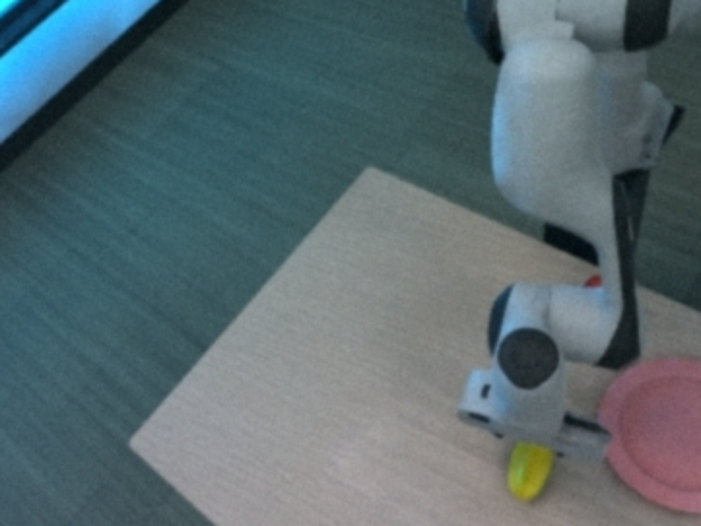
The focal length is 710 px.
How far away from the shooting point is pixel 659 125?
4.237 ft

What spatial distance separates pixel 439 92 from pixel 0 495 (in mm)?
1990

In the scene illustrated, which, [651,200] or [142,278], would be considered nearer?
[651,200]

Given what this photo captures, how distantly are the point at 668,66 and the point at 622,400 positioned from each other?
5.480 ft

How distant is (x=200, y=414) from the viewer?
52.59 inches

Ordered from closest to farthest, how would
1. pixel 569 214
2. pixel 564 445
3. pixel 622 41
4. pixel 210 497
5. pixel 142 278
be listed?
pixel 622 41 < pixel 569 214 < pixel 564 445 < pixel 210 497 < pixel 142 278

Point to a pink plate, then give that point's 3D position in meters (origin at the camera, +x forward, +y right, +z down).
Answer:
(686, 422), at (1.142, 0.524, 0.249)

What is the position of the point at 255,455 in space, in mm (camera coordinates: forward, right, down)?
(1268, -171, 345)

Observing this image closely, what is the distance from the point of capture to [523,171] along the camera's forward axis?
0.750 m

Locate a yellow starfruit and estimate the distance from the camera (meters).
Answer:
[521,470], 1.107 meters

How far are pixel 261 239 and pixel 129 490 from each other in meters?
0.902

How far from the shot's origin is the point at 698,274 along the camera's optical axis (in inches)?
79.22

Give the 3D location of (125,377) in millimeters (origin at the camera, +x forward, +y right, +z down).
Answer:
(2232, -719, 366)

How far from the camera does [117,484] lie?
6.678 feet

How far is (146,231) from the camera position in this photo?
2560 millimetres

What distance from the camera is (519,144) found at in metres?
0.735

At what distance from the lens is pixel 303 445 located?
4.128 feet

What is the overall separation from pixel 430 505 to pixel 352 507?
5.05 inches

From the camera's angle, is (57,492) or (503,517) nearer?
(503,517)
